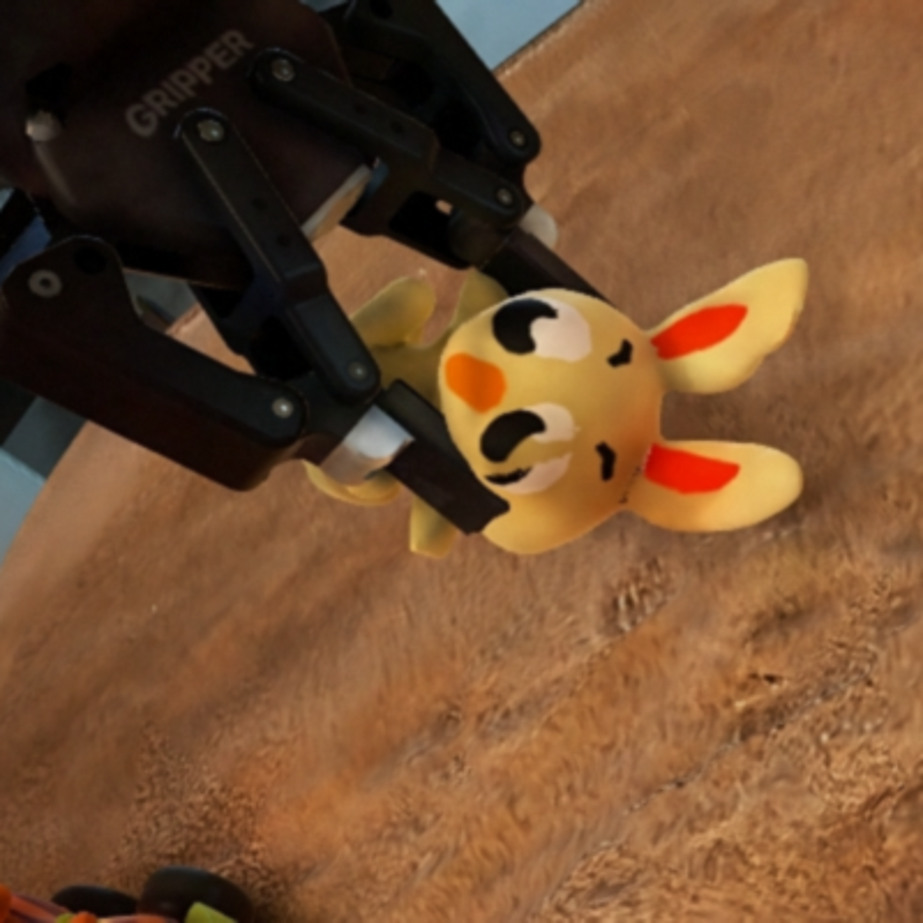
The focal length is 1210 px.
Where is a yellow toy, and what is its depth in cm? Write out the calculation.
Pixel: (513, 363)
Opposite edges: (578, 293), (586, 533)
Span in pixels = sqrt((586 - 578)^2 + (533 - 293)^2) = 240 px
Physical span: about 5.4 cm
Distance from the camera = focal length * physical span / span in pixels = 1210 * 5.4 / 240 = 27.2 cm
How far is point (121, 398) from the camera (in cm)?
23.2
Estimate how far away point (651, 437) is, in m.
0.266
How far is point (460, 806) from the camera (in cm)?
30.4
